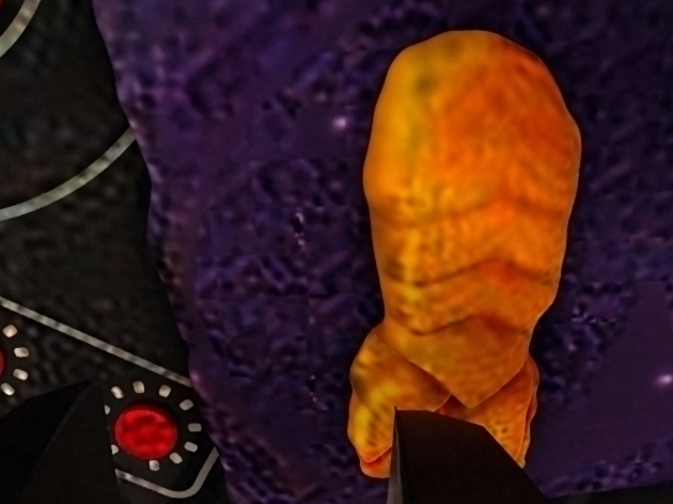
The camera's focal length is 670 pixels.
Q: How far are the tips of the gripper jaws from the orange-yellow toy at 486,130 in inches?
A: 2.0in
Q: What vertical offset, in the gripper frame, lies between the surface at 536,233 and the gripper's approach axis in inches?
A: up by 1.0in
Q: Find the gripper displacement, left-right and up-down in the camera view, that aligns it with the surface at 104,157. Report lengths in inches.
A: left by 1.2in, up by 1.2in
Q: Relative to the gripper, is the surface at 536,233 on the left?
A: no
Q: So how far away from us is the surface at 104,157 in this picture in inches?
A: 4.5in
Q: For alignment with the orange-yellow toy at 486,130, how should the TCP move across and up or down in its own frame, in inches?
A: right by 1.2in, up by 1.5in
